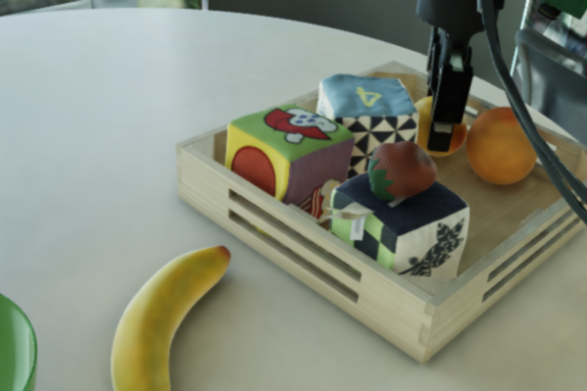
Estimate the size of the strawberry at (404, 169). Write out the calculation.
True span ~ 4.9 cm
Endpoints: (368, 175), (435, 164)
Apparent span = sqrt((435 - 368)**2 + (175 - 164)**2) = 68 px
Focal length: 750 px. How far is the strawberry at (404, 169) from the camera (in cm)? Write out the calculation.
Depth = focal length * true span / apparent span = 750 * 4.9 / 68 = 54.0 cm
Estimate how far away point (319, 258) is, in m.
0.572
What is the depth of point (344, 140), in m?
0.628
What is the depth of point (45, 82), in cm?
82.4
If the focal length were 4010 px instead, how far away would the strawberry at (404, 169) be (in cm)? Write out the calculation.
Depth = focal length * true span / apparent span = 4010 * 4.9 / 68 = 289.0 cm
